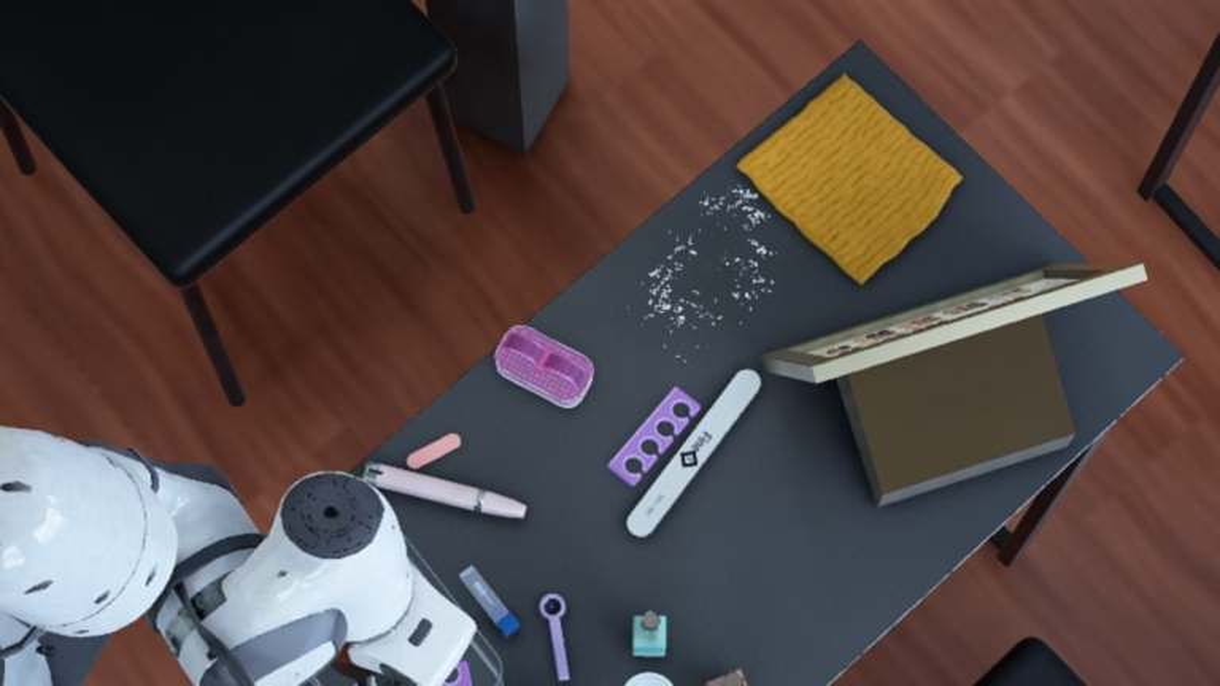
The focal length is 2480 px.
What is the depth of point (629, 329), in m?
2.123
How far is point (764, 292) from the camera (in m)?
2.133
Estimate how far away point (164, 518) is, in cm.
151.4
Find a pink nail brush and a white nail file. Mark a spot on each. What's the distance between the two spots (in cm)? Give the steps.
Pink nail brush: at (513, 362), depth ≈ 209.0 cm
White nail file: at (750, 385), depth ≈ 209.9 cm
Gap in the image plane ≈ 20.1 cm
Depth gap = 209.9 − 209.0 = 0.9 cm
Total distance = √(gap in the image plane² + depth gap²) = √(20.1² + 0.9²) = 20.1 cm
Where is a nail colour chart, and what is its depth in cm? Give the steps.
Location: (931, 386)
Edges: (947, 297), (1000, 467)
Apparent span = √((1000 − 947)² + (467 − 297)²) = 178 px
True span ≈ 15.4 cm
Depth = focal length × true span ÷ apparent span = 2480 × 15.4 ÷ 178 = 214.6 cm
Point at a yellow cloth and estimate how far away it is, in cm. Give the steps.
Location: (855, 172)
Edges: (791, 119), (916, 236)
Apparent span = √((916 − 791)² + (236 − 119)²) = 171 px
True span ≈ 15.2 cm
Depth = focal length × true span ÷ apparent span = 2480 × 15.2 ÷ 171 = 220.4 cm
